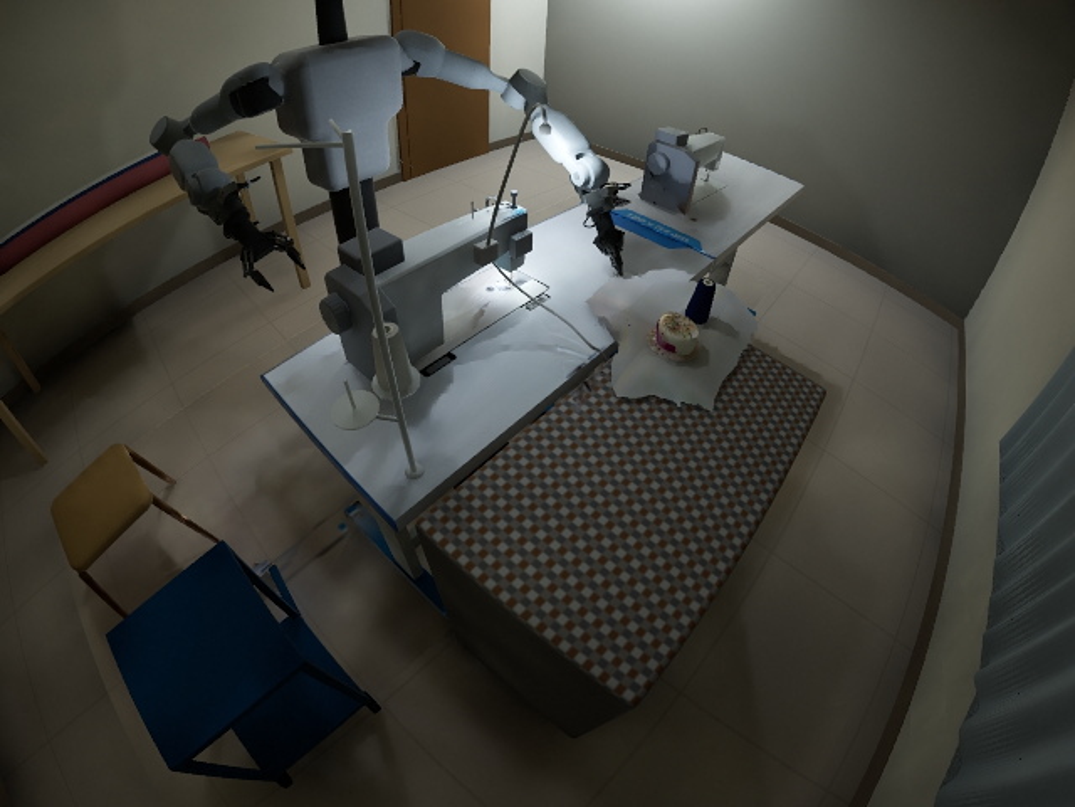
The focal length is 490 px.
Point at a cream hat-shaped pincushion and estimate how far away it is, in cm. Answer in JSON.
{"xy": [679, 338], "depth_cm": 100.7}
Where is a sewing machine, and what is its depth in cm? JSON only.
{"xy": [667, 190], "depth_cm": 155.5}
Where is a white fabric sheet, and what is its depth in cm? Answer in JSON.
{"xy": [634, 315], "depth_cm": 114.5}
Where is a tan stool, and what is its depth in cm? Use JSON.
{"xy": [93, 515], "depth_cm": 101.8}
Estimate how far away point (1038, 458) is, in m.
0.980
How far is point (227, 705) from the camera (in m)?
0.668
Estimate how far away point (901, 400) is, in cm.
213.9
